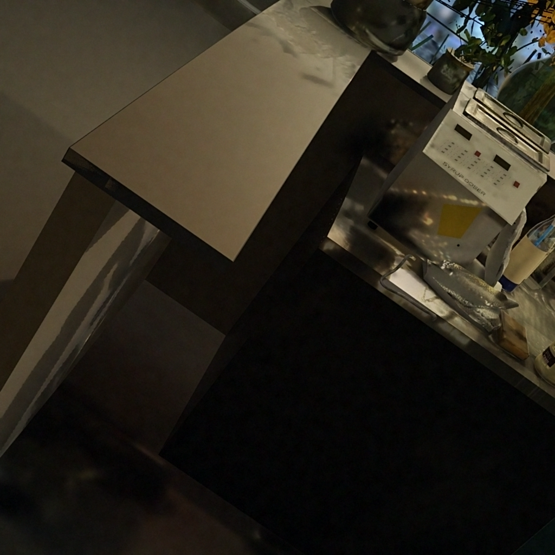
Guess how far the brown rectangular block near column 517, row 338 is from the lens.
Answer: 2.4 metres.
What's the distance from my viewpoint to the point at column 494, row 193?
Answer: 2.2 metres.
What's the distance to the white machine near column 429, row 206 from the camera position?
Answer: 2.4 metres.
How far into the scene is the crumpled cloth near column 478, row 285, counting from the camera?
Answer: 2.4 metres.
